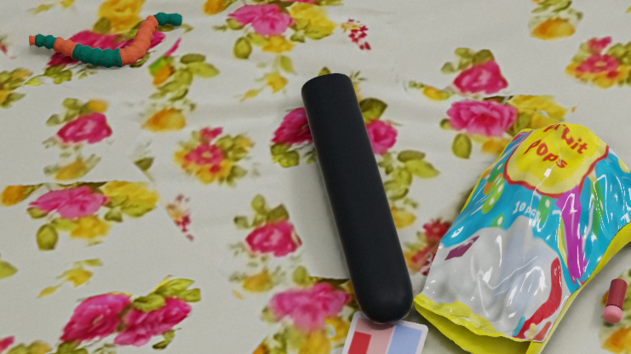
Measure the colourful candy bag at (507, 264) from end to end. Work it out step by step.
Real size ≈ 20.2 cm
Edge pixels: (439, 331), (618, 156)
Apparent size = √((618 - 439)² + (331 - 156)²) = 250 px
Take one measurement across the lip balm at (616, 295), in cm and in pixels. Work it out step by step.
Real size ≈ 3.6 cm
Edge pixels: (610, 323), (621, 279)
Apparent size = √((621 - 610)² + (323 - 279)²) = 45 px
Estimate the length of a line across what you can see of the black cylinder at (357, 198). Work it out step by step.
Real size ≈ 4.4 cm
Edge pixels: (330, 206), (384, 191)
Apparent size = √((384 - 330)² + (206 - 191)²) = 56 px
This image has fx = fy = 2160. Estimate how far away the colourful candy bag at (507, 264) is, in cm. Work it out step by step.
Depth = focal length × real size / apparent size = 2160 × 20.2 / 250 = 174.5 cm
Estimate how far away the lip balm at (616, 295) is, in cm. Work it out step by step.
Depth = focal length × real size / apparent size = 2160 × 3.6 / 45 = 172.8 cm
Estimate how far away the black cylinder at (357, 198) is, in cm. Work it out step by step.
Depth = focal length × real size / apparent size = 2160 × 4.4 / 56 = 169.7 cm
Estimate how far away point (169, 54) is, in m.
1.802
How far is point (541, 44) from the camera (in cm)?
180.6
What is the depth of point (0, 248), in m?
1.680
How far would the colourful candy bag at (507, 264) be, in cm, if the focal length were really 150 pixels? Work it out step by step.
Depth = focal length × real size / apparent size = 150 × 20.2 / 250 = 12.1 cm
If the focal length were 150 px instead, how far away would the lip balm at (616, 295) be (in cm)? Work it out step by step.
Depth = focal length × real size / apparent size = 150 × 3.6 / 45 = 12.0 cm
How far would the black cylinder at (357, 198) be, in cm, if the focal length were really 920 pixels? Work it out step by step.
Depth = focal length × real size / apparent size = 920 × 4.4 / 56 = 72.3 cm
